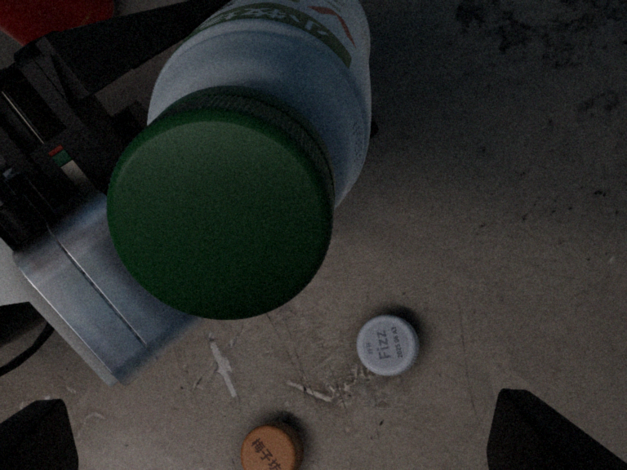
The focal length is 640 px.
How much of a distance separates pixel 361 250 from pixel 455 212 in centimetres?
5.3

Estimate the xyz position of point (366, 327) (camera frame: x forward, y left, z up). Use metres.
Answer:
(0.320, -0.026, -0.047)

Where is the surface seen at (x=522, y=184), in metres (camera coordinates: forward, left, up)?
(0.329, -0.108, 0.026)

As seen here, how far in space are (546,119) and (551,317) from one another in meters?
0.103

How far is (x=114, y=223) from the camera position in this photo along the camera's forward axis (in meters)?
0.110

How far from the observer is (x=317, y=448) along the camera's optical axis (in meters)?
0.328

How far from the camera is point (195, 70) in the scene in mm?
132

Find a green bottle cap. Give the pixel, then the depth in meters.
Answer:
(202, 244), 0.111 meters

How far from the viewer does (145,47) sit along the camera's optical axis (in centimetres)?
19.3

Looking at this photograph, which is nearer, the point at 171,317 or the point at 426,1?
the point at 171,317

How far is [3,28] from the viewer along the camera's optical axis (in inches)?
14.38

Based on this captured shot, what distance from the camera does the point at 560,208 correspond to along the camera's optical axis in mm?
322

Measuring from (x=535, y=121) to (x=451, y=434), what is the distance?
166 mm

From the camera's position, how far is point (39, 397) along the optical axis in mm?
374

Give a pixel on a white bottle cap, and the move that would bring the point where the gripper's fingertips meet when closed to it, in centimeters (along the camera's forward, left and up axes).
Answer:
[381,348], offset (21.9, -3.9, -2.7)

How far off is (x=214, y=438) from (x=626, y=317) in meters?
0.218

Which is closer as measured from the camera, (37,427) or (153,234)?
(37,427)

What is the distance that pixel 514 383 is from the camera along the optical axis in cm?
31.1

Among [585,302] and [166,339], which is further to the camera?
[585,302]
